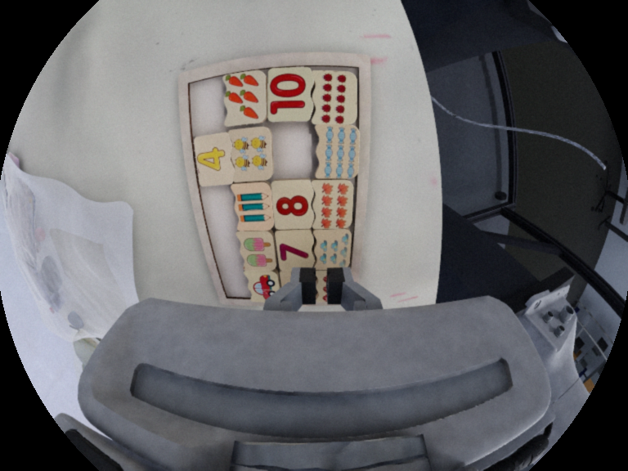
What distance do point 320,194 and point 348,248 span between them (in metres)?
0.047

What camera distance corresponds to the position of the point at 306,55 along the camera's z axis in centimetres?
10.4

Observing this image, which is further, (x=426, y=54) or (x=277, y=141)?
(x=426, y=54)

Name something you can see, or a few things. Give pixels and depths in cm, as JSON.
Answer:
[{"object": "large clear plastic bag", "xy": [91, 242], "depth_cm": 13.8}, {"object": "number tile", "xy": [289, 253], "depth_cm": 16.4}, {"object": "picture tile", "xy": [248, 163], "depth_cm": 13.3}]

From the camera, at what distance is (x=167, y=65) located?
0.330 feet

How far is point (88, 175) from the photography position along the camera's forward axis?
0.430 feet

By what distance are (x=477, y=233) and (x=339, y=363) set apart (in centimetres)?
46.6

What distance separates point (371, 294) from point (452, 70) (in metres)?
1.121

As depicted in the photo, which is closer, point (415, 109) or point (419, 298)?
point (415, 109)

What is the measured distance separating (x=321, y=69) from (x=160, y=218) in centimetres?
17.0

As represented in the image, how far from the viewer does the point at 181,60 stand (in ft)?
0.331

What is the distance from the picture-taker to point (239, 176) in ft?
0.447

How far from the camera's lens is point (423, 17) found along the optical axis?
0.166 m

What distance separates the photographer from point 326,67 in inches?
4.35

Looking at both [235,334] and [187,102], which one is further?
[187,102]

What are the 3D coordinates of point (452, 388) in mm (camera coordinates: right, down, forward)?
(48, 53, 52)

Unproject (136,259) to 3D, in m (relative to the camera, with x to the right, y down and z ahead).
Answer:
(-0.186, 0.025, 0.177)

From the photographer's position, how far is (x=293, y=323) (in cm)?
8.2
